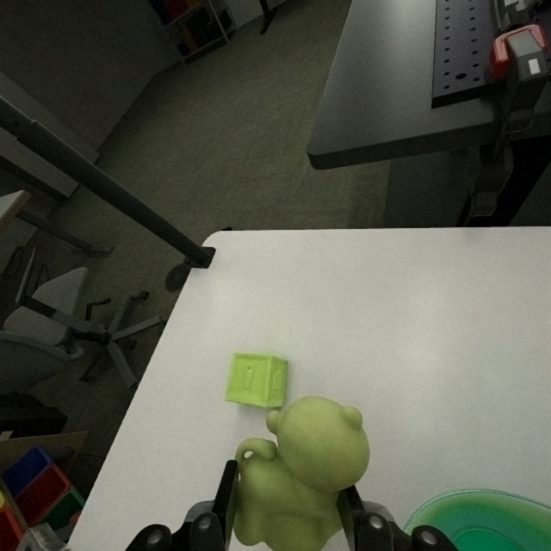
Roughly how far is the olive green toy located at x=268, y=499 from the lime green cube located at x=247, y=379 in the actual scene, in mm? Answer in a sentence. A straight line from the olive green toy located at x=268, y=499 to the lime green cube located at x=247, y=379 would be 148 mm long.
Please give distance of pixel x=94, y=413 from the chair located at x=31, y=325. (Unit: mm) Answer in a sentence. The Euclidean distance from pixel x=94, y=413 to the chair located at x=31, y=325 measures 631 mm.
What is the true 3D distance from pixel x=78, y=296 to pixel x=233, y=284, in mm? Tell me briefly. Straight-line distance, pixel x=78, y=296 to pixel x=233, y=284: 1299 mm.
